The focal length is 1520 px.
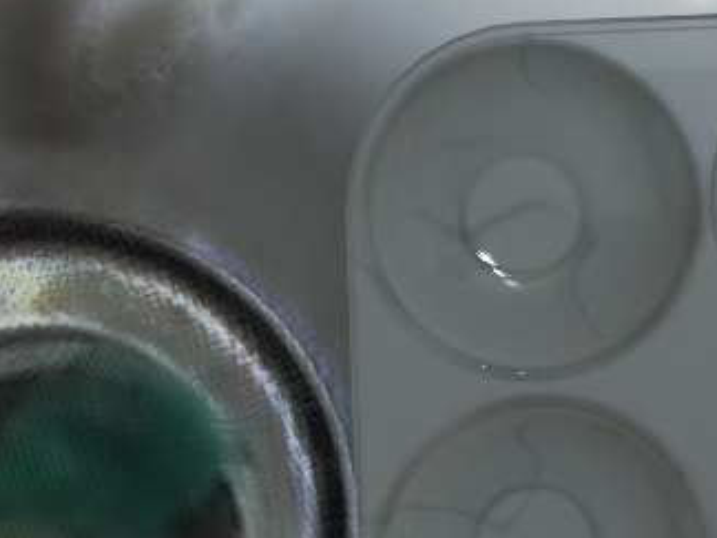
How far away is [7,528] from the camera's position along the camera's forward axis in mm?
257

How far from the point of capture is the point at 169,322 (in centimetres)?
24.1

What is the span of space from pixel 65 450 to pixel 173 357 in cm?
3.0

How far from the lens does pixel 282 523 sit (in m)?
0.239

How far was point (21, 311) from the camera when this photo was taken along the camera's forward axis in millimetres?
242

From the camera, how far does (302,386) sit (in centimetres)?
24.2

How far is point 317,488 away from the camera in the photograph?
0.789 feet

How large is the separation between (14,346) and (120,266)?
0.081 ft

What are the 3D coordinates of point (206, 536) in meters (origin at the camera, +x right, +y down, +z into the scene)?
(-0.025, 0.045, 0.253)

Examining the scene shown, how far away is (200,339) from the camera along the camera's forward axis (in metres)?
0.241

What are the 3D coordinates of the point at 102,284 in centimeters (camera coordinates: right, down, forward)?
(-4.0, 0.2, 24.1)

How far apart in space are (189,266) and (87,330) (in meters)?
0.020

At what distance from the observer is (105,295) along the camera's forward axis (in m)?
0.241

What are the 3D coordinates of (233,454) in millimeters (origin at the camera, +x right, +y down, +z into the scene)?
(-20, 30, 245)

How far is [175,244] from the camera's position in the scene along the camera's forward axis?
0.252 metres
